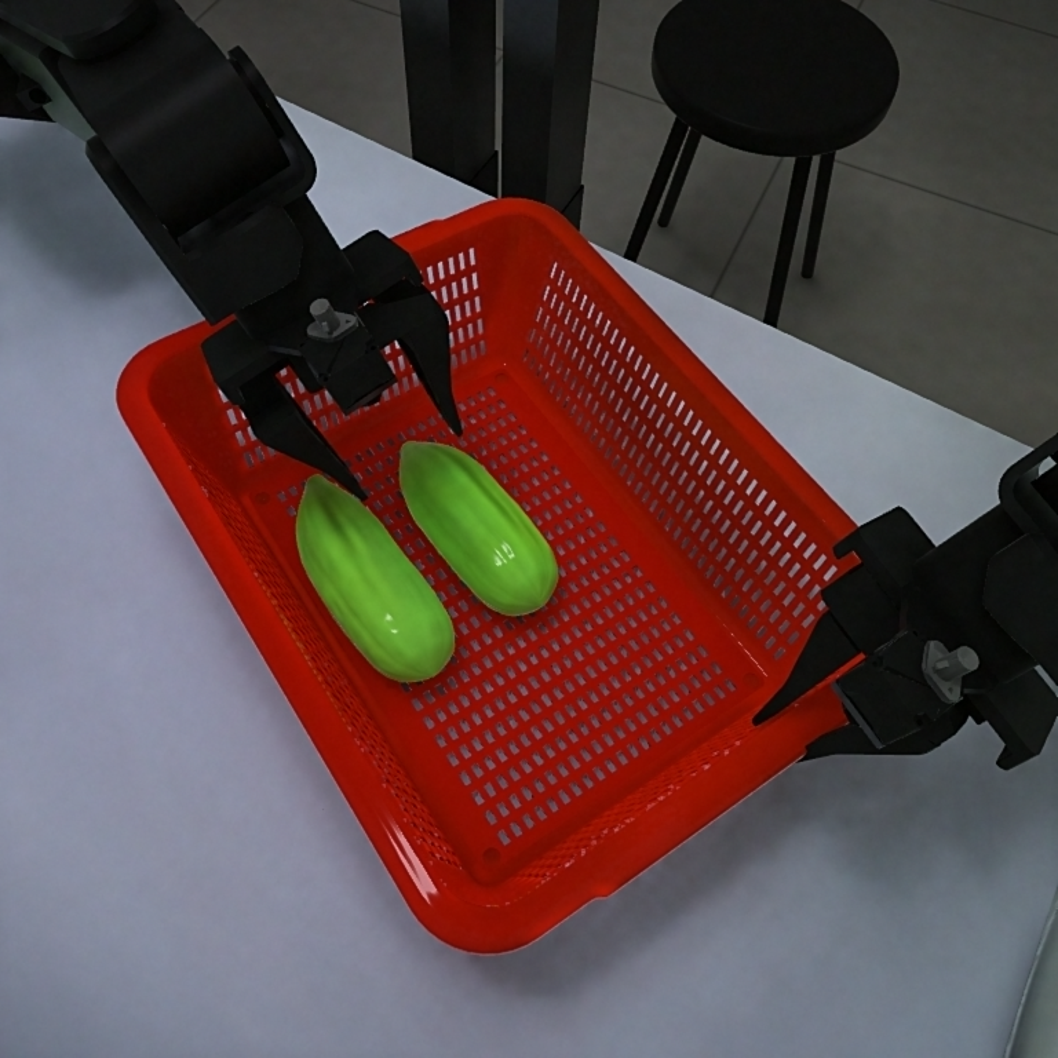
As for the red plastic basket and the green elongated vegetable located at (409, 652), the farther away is the green elongated vegetable.
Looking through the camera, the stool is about 126.5 centimetres away.
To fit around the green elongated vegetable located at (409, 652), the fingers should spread 4.9 centimetres.
